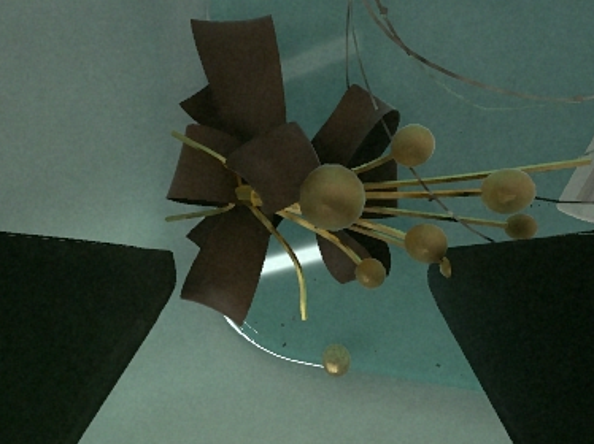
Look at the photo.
fingertip plane to the spot at column 208, row 218: 1.5 cm
Euclidean distance to the spot at column 353, row 97 from fingertips: 4.6 cm
wrist image vertical delta from the tool axis to the spot at column 208, row 218: 0.1 cm up
the spot at column 234, row 86 left/right of gripper: Left
the spot at column 234, row 86 depth along approach from the fingertips: 2.0 cm
left or right from the gripper to the spot at column 208, row 218: Left
